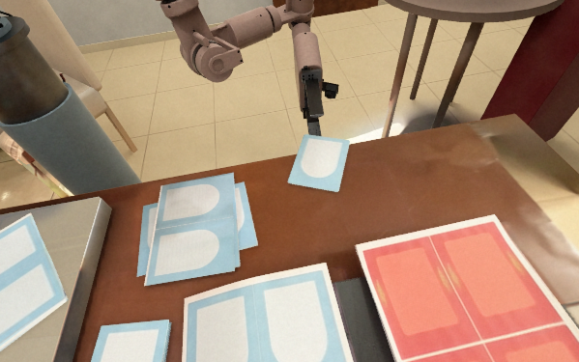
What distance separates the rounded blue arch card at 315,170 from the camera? 0.571 meters
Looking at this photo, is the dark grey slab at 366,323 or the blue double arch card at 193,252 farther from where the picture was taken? The blue double arch card
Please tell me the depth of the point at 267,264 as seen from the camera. 0.464 meters
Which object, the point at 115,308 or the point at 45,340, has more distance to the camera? The point at 115,308
